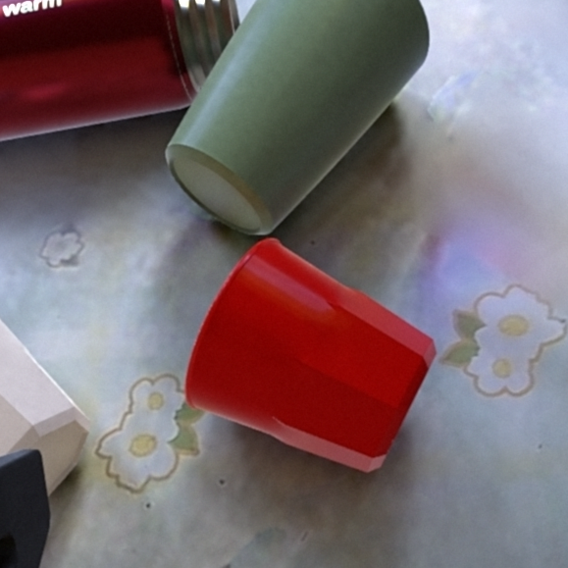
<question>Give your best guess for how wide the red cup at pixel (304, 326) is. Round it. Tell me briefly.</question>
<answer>It's about 7 centimetres across.</answer>
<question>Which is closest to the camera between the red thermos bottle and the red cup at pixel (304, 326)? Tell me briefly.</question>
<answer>It's the red cup.</answer>
